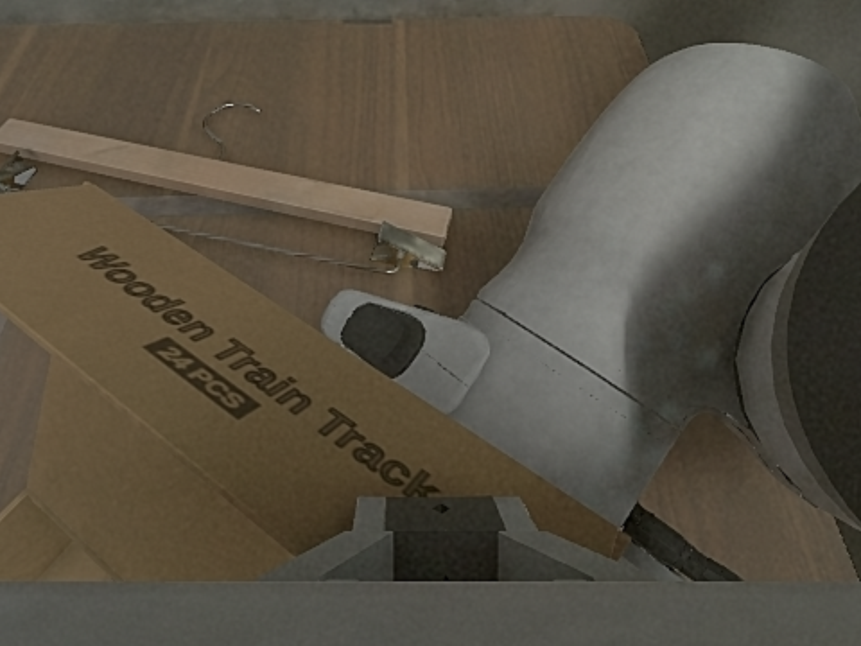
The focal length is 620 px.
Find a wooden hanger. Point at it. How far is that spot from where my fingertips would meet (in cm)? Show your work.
Where the fingertips would meet: pixel (437, 534), depth ≈ 11.5 cm
Wooden hanger: pixel (357, 209), depth ≈ 42.8 cm
Forward = object depth - fingertip depth = 42.8 - 11.5 = 31.3 cm
Right of the fingertips ≈ -3.4 cm
Down from the fingertips ≈ -7.4 cm
Distance = √(forward² + right² + down²) = √(31.3² + (-3.4)² + (-7.4)²) = 32.3 cm
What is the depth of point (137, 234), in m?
0.20
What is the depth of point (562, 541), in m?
0.09
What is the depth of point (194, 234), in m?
0.42
